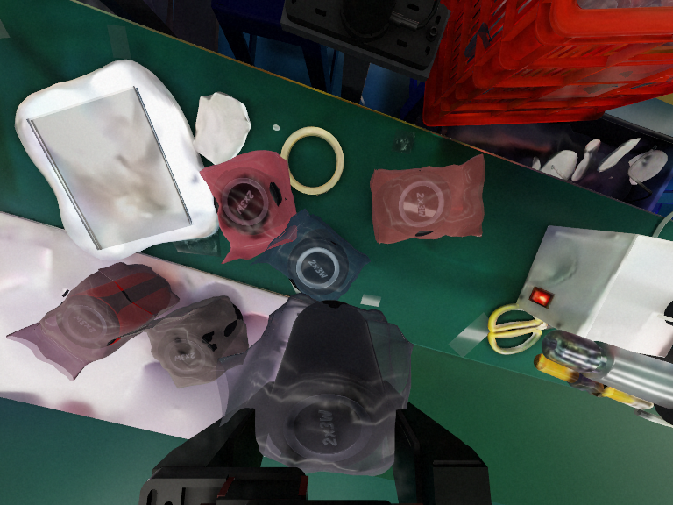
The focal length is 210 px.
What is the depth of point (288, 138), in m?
0.319
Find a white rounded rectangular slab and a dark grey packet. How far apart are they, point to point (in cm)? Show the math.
White rounded rectangular slab: at (93, 145), depth ≈ 30.0 cm
Dark grey packet: at (311, 399), depth ≈ 11.7 cm
Offset across the image ≈ 40.4 cm
Depth offset = 30.0 − 11.7 = 18.3 cm
Straight-line distance = √(offset across the image² + depth offset²) = √(40.4² + 18.3²) = 44.4 cm
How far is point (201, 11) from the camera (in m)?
0.804
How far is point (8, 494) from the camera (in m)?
0.480
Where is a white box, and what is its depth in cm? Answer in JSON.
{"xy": [601, 330], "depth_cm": 28.3}
